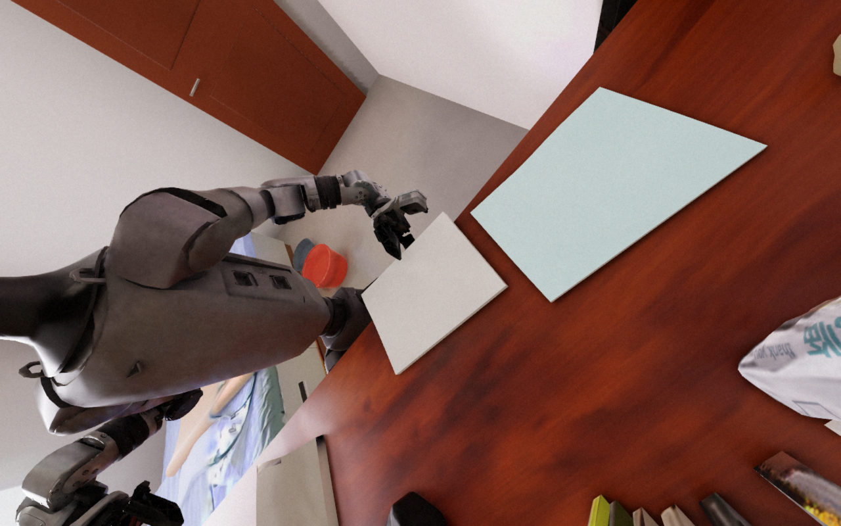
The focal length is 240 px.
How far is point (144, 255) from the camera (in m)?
0.24
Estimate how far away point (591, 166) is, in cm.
30.8
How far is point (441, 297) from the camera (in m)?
0.38
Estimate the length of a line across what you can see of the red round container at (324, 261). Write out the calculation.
Actual span ≈ 34.3 cm
Edges: (306, 257), (343, 280)
Apparent span = √((343 - 306)² + (280 - 257)²) = 44 px
